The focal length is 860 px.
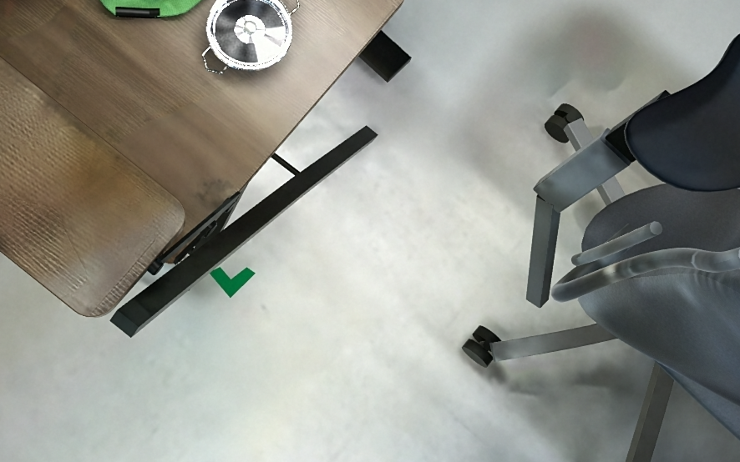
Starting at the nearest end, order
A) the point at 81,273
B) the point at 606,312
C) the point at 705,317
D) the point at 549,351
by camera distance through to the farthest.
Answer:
the point at 81,273
the point at 705,317
the point at 606,312
the point at 549,351

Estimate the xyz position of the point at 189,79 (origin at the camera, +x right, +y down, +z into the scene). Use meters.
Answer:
(-0.213, -0.179, 1.013)

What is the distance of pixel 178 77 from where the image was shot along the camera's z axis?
1.012m

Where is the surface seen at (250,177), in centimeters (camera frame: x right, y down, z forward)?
(-14.0, -6.3, 100.3)

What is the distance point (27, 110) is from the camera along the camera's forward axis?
2.796 ft

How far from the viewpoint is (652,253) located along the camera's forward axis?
36.44 inches

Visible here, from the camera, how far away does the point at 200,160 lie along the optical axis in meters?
0.998

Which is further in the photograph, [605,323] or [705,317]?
[605,323]

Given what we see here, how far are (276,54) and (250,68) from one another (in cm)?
3.4

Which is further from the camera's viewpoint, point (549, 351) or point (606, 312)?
point (549, 351)

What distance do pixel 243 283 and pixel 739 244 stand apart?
0.897 meters

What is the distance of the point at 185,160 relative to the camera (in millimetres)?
996

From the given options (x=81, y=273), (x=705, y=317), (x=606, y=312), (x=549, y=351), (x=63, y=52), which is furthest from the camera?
(x=549, y=351)

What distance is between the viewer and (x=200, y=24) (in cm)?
102.7

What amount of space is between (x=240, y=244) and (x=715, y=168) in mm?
563

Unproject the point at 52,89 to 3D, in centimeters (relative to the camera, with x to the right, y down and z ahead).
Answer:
(-36.4, -16.2, 98.9)

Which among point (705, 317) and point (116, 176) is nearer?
point (116, 176)

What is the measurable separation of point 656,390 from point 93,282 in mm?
1154

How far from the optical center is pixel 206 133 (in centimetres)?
100.5

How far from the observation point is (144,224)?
0.848 m

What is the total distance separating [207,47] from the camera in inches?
40.29

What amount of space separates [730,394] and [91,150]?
2.653 ft

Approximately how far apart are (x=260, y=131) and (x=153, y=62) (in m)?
0.148
